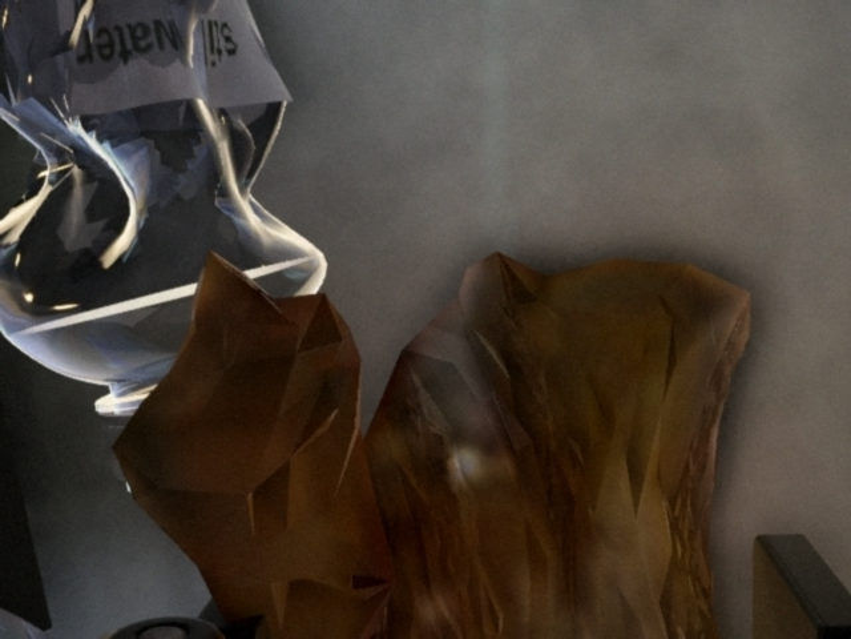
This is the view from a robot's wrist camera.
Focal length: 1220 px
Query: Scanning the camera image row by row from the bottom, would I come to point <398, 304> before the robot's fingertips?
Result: no
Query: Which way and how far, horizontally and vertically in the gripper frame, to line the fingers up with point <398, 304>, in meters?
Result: left: 0.022 / up: 0.037
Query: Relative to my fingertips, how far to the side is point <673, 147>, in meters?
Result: right: 0.023
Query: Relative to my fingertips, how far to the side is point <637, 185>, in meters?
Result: right: 0.017
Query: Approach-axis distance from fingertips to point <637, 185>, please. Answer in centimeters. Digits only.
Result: 2.8
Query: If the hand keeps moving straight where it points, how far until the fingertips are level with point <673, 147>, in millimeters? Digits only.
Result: 27
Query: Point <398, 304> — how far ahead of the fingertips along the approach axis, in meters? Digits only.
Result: 0.038
